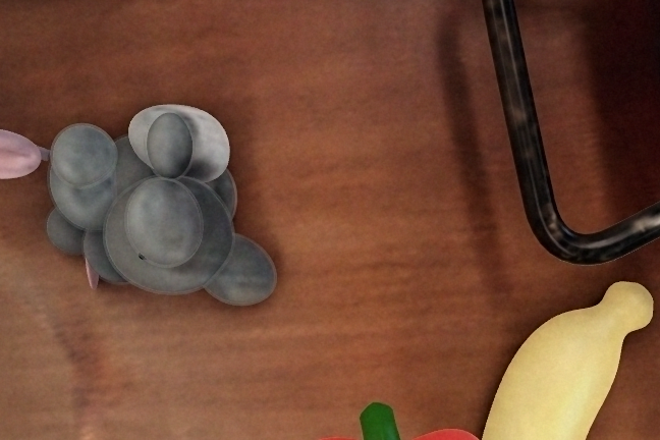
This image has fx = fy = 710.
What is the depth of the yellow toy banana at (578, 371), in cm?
19.6
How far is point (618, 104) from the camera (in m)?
0.222
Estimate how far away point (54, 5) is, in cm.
21.5
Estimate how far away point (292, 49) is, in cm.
21.8
